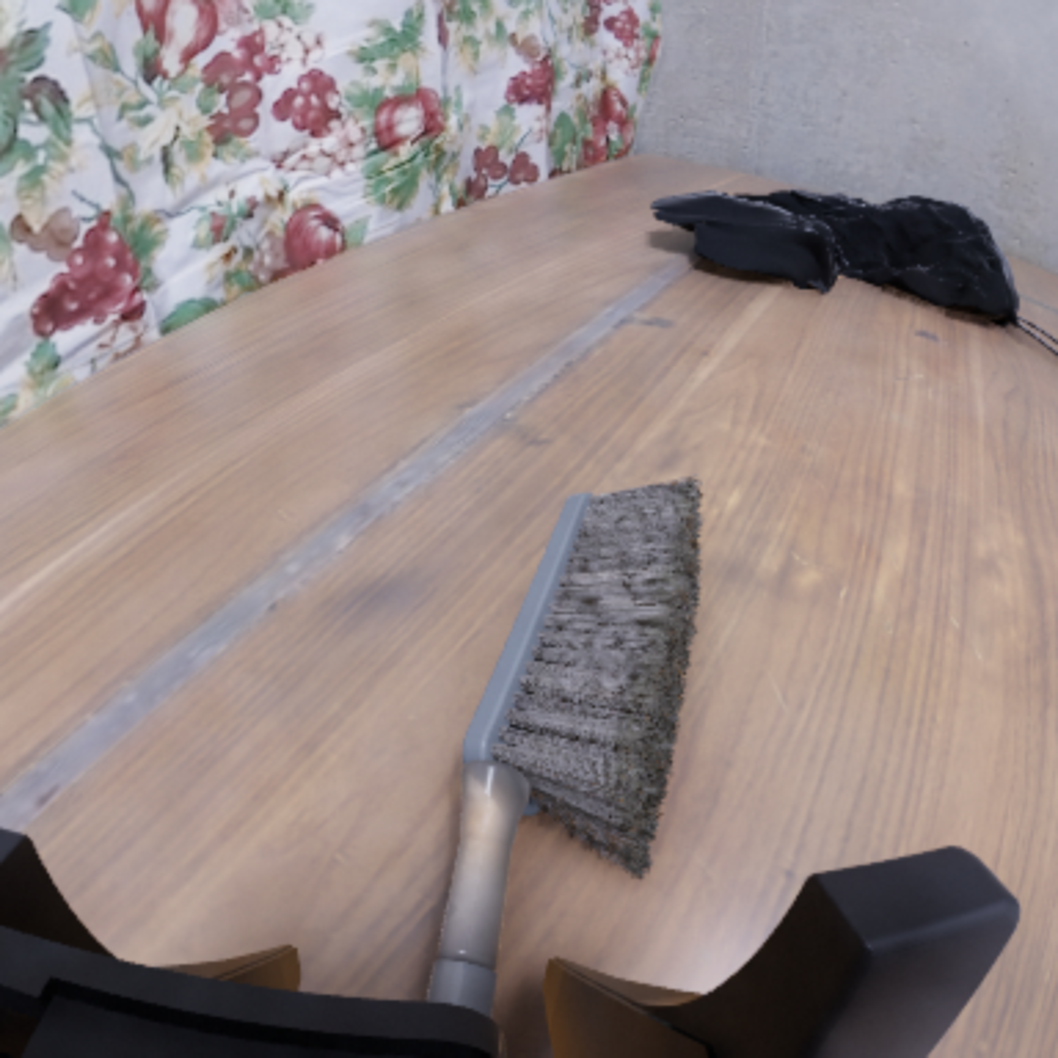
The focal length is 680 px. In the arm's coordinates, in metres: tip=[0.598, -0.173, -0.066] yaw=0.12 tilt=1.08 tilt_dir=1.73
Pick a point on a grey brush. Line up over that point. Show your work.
Grey brush: at (604, 725)
Where the gripper would land: (428, 983)
Offset right in the image ≈ 0.047 m
Offset up in the image ≈ 0.062 m
Image right, in the arm's axes = (cos(yaw), sin(yaw)) = (cos(0.12), sin(0.12)) = (0.993, 0.120)
Image up, in the arm's axes = (-sin(yaw), cos(yaw)) = (-0.120, 0.993)
Move = offset right · image right + offset up · image up = 0.047 · (0.993, 0.120) + 0.062 · (-0.120, 0.993) = (0.039, 0.067) m
Goal = tip + move = (0.598, -0.173) + (0.039, 0.067) = (0.637, -0.106) m
Length of the move = √(0.039² + 0.067²) = 0.078 m
Lined up to begin with (within 0.02 m)? 0.078 ≥ 0.02, so no
